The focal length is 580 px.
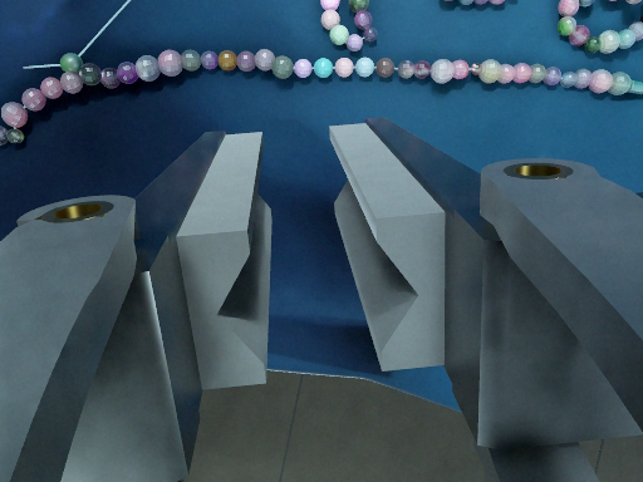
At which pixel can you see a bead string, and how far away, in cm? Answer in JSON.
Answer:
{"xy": [448, 70], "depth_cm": 24.6}

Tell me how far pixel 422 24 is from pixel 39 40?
16.0 cm

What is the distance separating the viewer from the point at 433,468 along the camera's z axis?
106.1 cm

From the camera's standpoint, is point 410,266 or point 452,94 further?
point 452,94

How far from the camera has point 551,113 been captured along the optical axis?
0.263m

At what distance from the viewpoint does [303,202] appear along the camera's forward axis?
25.0 cm

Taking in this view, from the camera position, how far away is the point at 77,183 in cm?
23.4

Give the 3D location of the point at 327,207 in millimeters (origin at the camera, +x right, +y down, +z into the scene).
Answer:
(2, -14, 252)

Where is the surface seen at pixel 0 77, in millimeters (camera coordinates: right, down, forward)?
(-127, -65, 228)

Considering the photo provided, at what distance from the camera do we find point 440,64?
24.6cm

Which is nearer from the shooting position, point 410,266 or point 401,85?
point 410,266

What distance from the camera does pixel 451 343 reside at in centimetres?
6.4

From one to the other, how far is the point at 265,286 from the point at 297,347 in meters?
0.171

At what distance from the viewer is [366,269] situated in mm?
86

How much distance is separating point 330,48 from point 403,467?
95.6 cm

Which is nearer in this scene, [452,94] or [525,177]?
[525,177]

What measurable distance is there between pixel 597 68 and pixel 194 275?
0.263 meters

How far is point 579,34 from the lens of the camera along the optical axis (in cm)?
26.0
